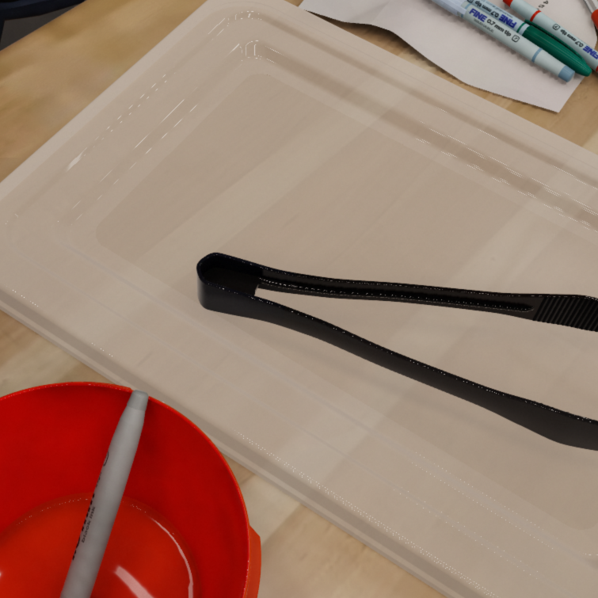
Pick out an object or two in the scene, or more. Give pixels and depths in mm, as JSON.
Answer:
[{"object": "black utensil", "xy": [237, 291], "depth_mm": 462}]

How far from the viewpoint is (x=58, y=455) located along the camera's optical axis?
404 millimetres

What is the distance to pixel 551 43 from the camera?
0.610 meters

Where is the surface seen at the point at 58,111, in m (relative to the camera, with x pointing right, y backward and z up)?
(-0.145, -0.561, 0.113)

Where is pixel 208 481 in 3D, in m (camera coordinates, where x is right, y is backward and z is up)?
(-0.037, -0.384, -0.075)

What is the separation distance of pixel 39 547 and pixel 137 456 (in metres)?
0.060

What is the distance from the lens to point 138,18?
24.07 inches

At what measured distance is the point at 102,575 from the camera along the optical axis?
1.330 feet

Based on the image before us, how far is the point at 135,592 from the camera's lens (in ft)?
1.321

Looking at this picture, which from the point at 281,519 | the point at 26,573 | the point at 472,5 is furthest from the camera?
the point at 472,5

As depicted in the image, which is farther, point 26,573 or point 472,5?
point 472,5

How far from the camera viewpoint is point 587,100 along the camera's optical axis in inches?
23.74

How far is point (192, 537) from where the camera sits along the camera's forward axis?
0.410 m

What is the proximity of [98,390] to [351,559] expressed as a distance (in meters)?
0.142

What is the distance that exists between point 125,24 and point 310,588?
15.01 inches

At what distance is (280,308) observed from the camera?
46.2 cm

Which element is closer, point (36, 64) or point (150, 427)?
point (150, 427)
